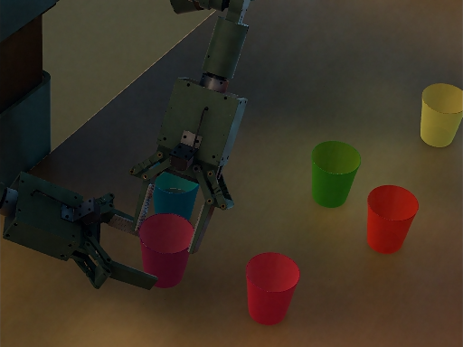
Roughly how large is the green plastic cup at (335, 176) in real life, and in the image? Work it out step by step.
Physical size ≈ 10.4 cm
Edge pixels: (335, 140), (335, 207)
Size in the image = 207 - 140 = 67 px
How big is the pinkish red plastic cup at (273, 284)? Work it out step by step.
Physical size ≈ 10.3 cm
Edge pixels: (273, 252), (273, 324)
Size in the image = 324 - 252 = 72 px
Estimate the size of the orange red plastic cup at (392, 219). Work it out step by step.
Physical size ≈ 10.2 cm
Edge pixels: (392, 185), (392, 252)
Size in the image = 252 - 185 = 67 px
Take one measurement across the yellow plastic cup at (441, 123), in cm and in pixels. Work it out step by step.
Physical size ≈ 10.5 cm
Edge pixels: (440, 147), (443, 83)
Size in the image = √((443 - 440)² + (147 - 83)²) = 64 px
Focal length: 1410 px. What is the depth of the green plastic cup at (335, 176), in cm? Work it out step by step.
Distance = focal length × physical size / size in the image = 1410 × 10.4 / 67 = 218.9 cm
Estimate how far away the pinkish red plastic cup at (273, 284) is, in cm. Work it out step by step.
Distance = focal length × physical size / size in the image = 1410 × 10.3 / 72 = 201.7 cm
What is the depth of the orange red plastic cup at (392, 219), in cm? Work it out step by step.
Distance = focal length × physical size / size in the image = 1410 × 10.2 / 67 = 214.7 cm
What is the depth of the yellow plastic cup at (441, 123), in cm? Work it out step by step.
Distance = focal length × physical size / size in the image = 1410 × 10.5 / 64 = 231.3 cm
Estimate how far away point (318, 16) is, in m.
2.572
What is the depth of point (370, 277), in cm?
210.3
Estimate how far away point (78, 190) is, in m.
2.189
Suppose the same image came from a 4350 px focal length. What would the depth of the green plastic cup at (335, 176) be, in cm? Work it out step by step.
Distance = focal length × physical size / size in the image = 4350 × 10.4 / 67 = 675.2 cm
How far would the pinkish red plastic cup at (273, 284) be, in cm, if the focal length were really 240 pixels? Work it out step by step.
Distance = focal length × physical size / size in the image = 240 × 10.3 / 72 = 34.3 cm
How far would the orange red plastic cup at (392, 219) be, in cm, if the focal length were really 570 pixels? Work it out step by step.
Distance = focal length × physical size / size in the image = 570 × 10.2 / 67 = 86.8 cm
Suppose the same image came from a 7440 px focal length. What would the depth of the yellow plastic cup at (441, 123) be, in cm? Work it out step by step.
Distance = focal length × physical size / size in the image = 7440 × 10.5 / 64 = 1220.6 cm
